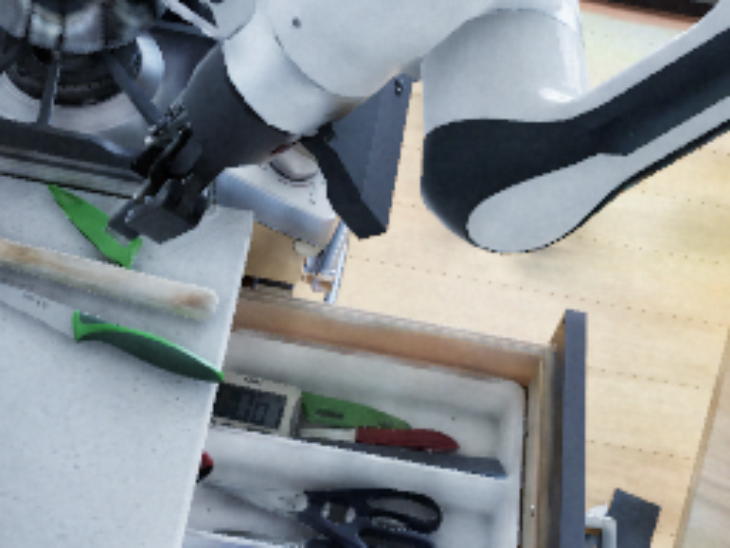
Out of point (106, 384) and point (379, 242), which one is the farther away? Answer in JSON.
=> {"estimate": "point (379, 242)"}
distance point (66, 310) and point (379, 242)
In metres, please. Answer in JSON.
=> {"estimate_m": 1.282}
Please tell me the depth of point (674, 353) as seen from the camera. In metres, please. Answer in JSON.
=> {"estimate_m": 2.148}
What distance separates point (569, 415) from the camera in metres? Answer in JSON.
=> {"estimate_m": 1.008}
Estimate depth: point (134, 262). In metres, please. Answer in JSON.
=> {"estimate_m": 0.976}
